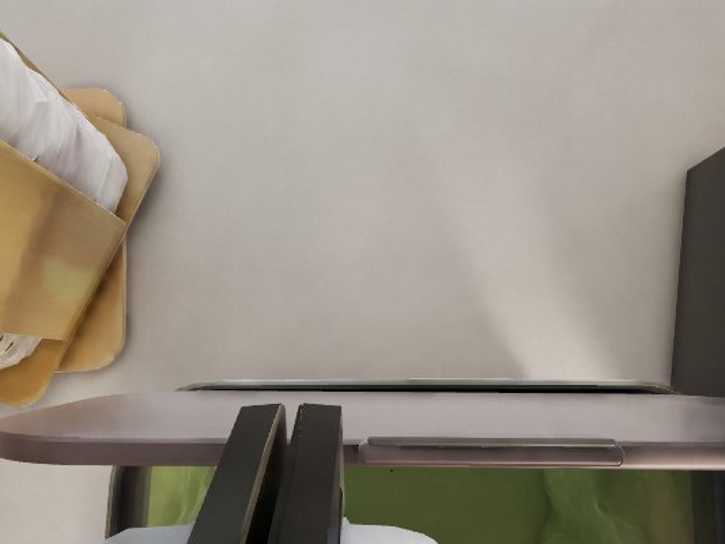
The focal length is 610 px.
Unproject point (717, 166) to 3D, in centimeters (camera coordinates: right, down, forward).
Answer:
(25.7, -7.6, 44.4)

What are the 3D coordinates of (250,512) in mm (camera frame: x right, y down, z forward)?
(-13, 27, 69)

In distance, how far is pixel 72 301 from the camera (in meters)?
0.425

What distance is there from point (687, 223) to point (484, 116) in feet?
0.582

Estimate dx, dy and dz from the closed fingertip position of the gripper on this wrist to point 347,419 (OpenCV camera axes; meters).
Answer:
(0.007, 0.009, 0.062)

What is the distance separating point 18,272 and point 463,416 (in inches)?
11.47

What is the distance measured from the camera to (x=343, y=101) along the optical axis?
50.0 centimetres

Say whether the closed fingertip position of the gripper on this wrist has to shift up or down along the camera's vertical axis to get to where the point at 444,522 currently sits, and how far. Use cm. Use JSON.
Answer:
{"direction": "down", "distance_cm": 14.8}

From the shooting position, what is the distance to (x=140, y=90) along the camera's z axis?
500mm

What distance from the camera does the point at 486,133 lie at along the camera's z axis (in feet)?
1.627

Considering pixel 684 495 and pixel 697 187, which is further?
pixel 697 187

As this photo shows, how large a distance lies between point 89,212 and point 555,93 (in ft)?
1.206

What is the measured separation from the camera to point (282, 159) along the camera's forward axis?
49.1cm

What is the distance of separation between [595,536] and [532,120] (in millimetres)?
311

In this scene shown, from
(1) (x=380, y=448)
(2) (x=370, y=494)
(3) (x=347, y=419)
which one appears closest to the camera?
(1) (x=380, y=448)

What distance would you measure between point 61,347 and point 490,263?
1.064 feet

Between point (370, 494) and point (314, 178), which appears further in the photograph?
point (314, 178)

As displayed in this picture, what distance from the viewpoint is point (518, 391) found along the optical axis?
25.2cm

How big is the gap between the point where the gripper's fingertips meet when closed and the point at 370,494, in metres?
0.364

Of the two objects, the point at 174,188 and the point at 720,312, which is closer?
the point at 720,312

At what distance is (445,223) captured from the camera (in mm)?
483

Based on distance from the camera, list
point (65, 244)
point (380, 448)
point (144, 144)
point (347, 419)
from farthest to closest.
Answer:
point (144, 144) → point (65, 244) → point (347, 419) → point (380, 448)

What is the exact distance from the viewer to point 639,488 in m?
0.305

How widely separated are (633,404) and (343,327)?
0.282 meters

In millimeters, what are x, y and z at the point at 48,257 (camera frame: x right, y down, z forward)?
(-192, -9, 374)

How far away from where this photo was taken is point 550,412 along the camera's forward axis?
181mm

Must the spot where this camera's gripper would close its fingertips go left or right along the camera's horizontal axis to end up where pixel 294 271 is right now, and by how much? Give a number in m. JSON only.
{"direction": "left", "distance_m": 0.042}
